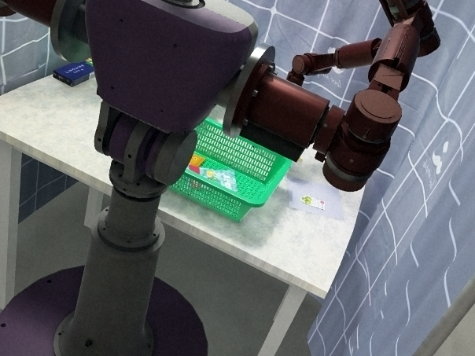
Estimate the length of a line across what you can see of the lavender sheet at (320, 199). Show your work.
Actual size ≈ 15.7 cm
Endpoints: (288, 191), (341, 204)
Size in the image = √((341 - 288)² + (204 - 191)²) = 55 px
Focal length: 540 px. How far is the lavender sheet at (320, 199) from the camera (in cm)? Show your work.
Depth = focal length · actual size / size in the image = 540 · 15.7 / 55 = 154.1 cm
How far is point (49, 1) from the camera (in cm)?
93.9
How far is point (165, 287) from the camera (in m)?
1.65
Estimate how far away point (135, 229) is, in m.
1.15
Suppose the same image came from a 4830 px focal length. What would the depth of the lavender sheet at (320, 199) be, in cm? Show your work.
Depth = focal length · actual size / size in the image = 4830 · 15.7 / 55 = 1378.7 cm
